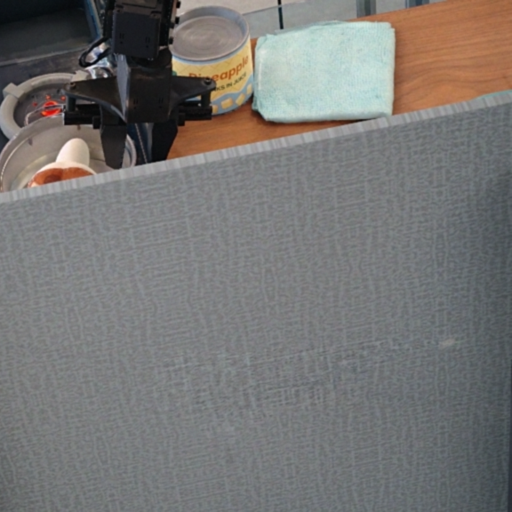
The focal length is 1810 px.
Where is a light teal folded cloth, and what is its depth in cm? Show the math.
Position in the image: (336, 60)
Endpoints: (254, 74), (394, 66)
Span in pixels = sqrt((394 - 254)^2 + (74 - 66)^2) = 140 px
Actual span: about 10.8 cm
Depth = focal length * actual span / span in pixels = 1810 * 10.8 / 140 = 139.6 cm
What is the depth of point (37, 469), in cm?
111.8
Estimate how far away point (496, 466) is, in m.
1.192
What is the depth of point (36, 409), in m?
1.080
